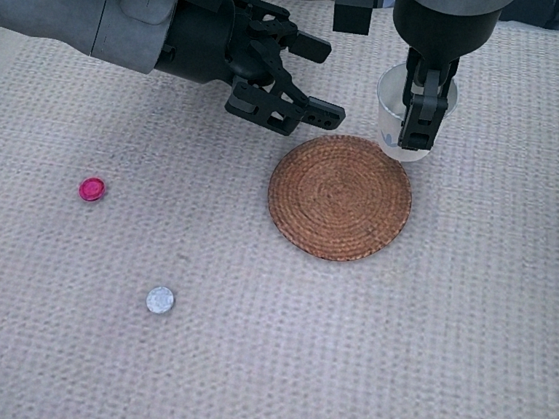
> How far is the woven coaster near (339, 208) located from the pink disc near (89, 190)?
28 centimetres
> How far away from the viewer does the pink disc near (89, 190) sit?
61 centimetres
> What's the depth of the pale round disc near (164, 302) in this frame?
55 centimetres
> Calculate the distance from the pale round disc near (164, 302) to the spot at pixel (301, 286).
14 centimetres
